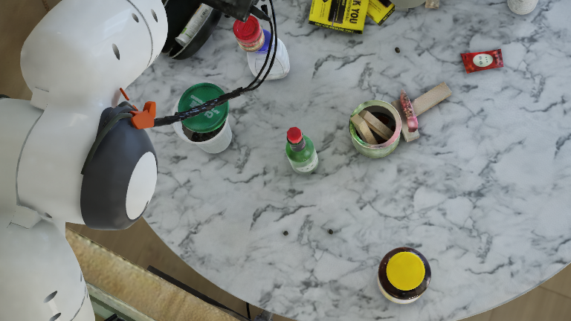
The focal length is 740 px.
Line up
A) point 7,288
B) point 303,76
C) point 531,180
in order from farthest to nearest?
point 303,76 → point 531,180 → point 7,288

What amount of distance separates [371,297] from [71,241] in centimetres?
55.6

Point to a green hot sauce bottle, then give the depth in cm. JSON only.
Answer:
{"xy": [306, 162], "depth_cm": 122.6}

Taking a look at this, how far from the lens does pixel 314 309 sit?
124.4 centimetres

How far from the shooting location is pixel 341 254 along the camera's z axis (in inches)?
49.68

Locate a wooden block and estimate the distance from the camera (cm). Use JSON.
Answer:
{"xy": [421, 106], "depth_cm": 129.5}

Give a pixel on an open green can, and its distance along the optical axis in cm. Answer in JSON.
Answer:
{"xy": [369, 105], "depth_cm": 126.1}

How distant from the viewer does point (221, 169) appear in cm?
132.7

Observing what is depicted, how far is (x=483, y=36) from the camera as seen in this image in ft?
4.363

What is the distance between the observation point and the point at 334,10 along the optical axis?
136.1cm

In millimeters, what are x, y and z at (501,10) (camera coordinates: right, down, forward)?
(392, -272, 1338)

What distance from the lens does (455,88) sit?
4.303 ft

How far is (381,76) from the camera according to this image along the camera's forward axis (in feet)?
4.378

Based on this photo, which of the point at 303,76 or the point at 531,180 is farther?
the point at 303,76

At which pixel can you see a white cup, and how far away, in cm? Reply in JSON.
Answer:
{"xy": [224, 134], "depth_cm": 126.7}

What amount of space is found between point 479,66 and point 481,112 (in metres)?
0.084

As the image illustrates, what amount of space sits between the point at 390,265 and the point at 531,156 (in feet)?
1.175

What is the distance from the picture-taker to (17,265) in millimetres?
677

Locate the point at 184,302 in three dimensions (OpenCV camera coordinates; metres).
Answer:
(-0.179, 0.252, 1.304)

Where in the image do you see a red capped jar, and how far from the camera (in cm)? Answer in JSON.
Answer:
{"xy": [250, 45], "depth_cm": 120.0}

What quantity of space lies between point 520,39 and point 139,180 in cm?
86.9

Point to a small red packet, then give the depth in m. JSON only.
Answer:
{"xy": [473, 66], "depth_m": 1.310}

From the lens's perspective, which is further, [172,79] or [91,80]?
[172,79]
